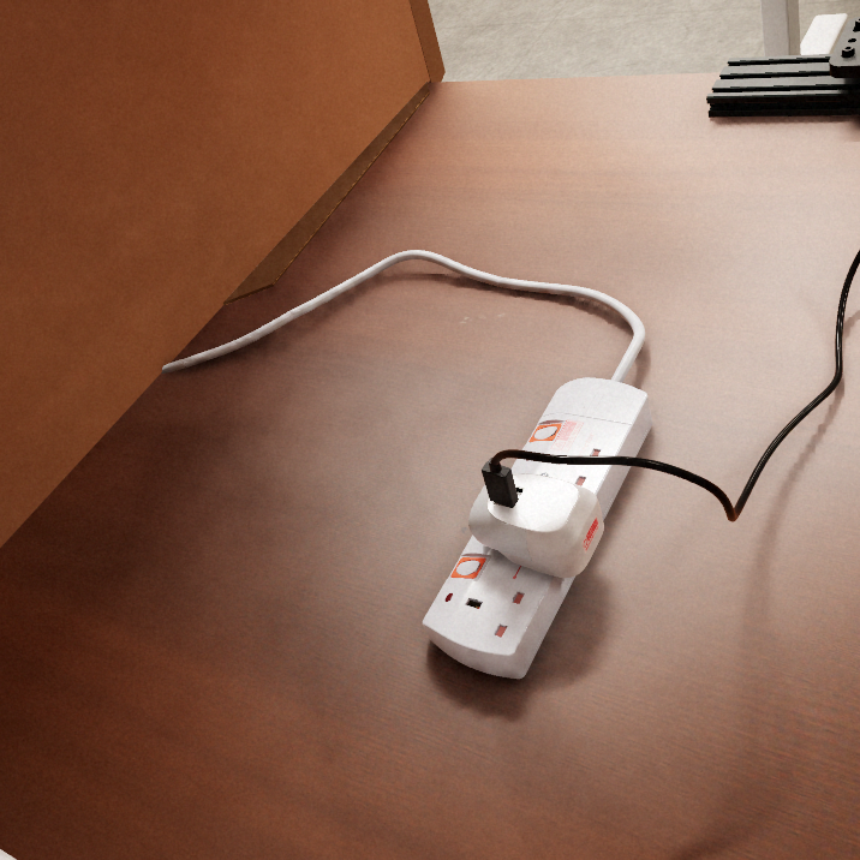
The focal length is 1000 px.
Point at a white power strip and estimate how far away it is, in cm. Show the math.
Location: (478, 632)
Edges: (444, 582), (545, 634)
Size in pixels = √((545 - 444)² + (634 - 582)²) = 114 px
Real size ≈ 6.6 cm
Distance = focal length × real size / size in pixels = 1000 × 6.6 / 114 = 57.9 cm
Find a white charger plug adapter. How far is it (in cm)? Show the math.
Location: (566, 524)
Edges: (475, 500), (599, 542)
Size in pixels = √((599 - 475)² + (542 - 500)²) = 131 px
Real size ≈ 7.1 cm
Distance = focal length × real size / size in pixels = 1000 × 7.1 / 131 = 54.2 cm
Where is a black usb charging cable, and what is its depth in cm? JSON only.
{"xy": [700, 481], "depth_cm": 46.0}
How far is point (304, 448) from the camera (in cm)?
72.7
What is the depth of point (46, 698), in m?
0.648
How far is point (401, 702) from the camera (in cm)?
55.8
